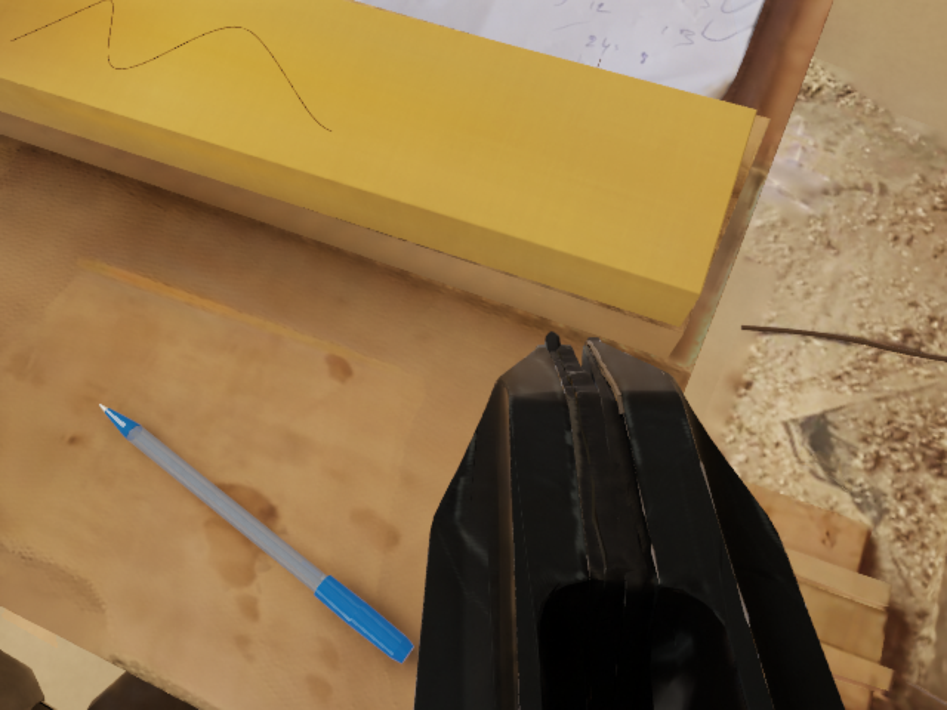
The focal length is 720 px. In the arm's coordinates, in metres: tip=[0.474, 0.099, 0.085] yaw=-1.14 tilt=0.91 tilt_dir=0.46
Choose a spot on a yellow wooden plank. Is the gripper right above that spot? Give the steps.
Yellow wooden plank: at (595, 185)
Spot straight below the gripper: (541, 483)
Error right in the image ≈ 0.016 m
Error up in the image ≈ 0.086 m
Image right, in the arm's axes = (cos(yaw), sin(yaw)) = (cos(-1.14), sin(-1.14)) = (0.418, -0.909)
Image up, in the arm's axes = (-sin(yaw), cos(yaw)) = (0.909, 0.418)
Move = error right × image right + error up × image up = 0.016 × (0.418, -0.909) + 0.086 × (0.909, 0.418) = (0.085, 0.021) m
New position = tip + move = (0.474, 0.099) + (0.085, 0.021) = (0.559, 0.120) m
Distance to move = √(0.085² + 0.021²) = 0.088 m
Lined up (within 0.02 m)? 0.088 ≥ 0.02, so no
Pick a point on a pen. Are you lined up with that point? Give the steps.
Pen: at (172, 466)
Spot straight below the gripper: (541, 483)
Error right in the image ≈ -0.135 m
Error up in the image ≈ 0.004 m
Image right, in the arm's axes = (cos(yaw), sin(yaw)) = (cos(-1.14), sin(-1.14)) = (0.418, -0.909)
Image up, in the arm's axes = (-sin(yaw), cos(yaw)) = (0.909, 0.418)
Move = error right × image right + error up × image up = -0.135 × (0.418, -0.909) + 0.004 × (0.909, 0.418) = (-0.053, 0.124) m
New position = tip + move = (0.474, 0.099) + (-0.053, 0.124) = (0.421, 0.223) m
Distance to move = √((-0.053)² + 0.124²) = 0.135 m
Lined up (within 0.02 m)? 0.135 ≥ 0.02, so no
